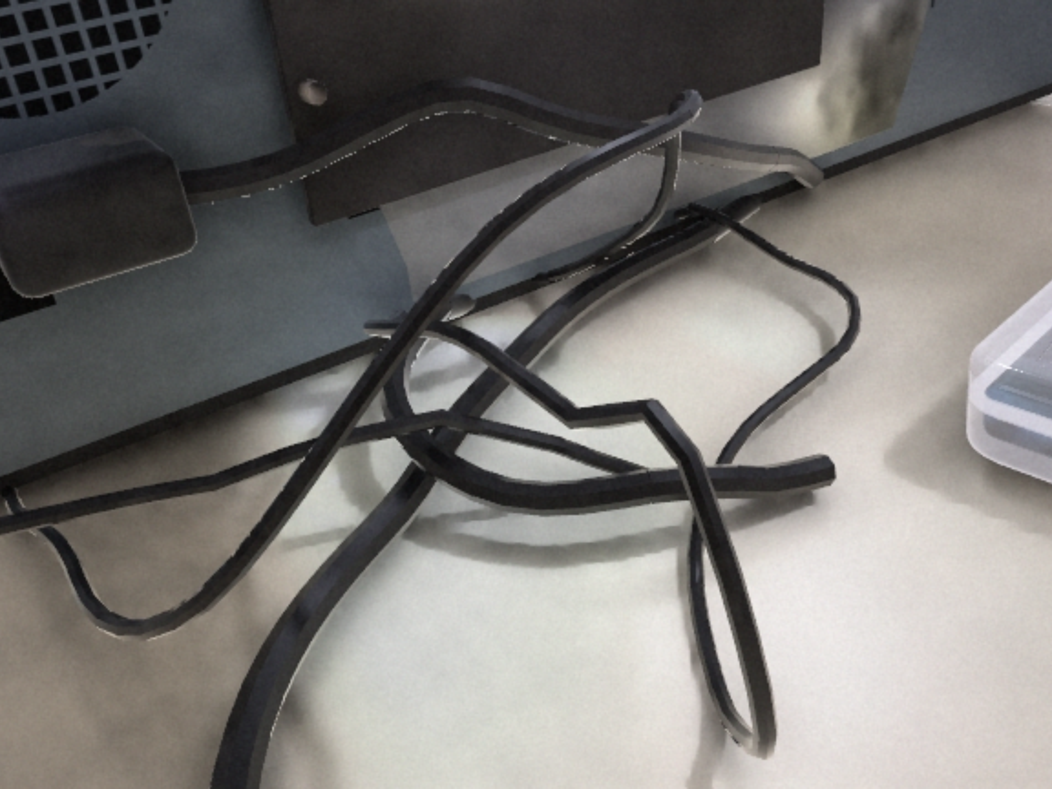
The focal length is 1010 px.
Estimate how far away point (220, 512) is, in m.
0.226
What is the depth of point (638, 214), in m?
0.303
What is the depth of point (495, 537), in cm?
20.8
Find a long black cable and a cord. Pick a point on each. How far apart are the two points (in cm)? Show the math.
Long black cable: pixel (391, 519), depth: about 20.5 cm
Cord: pixel (554, 503), depth: about 19.3 cm
Gap across the image: about 3.3 cm
Depth gap = 20.5 - 19.3 = 1.2 cm
Straight-line distance = sqrt(gap across the image^2 + depth gap^2) = sqrt(3.3^2 + 1.2^2) = 3.5 cm
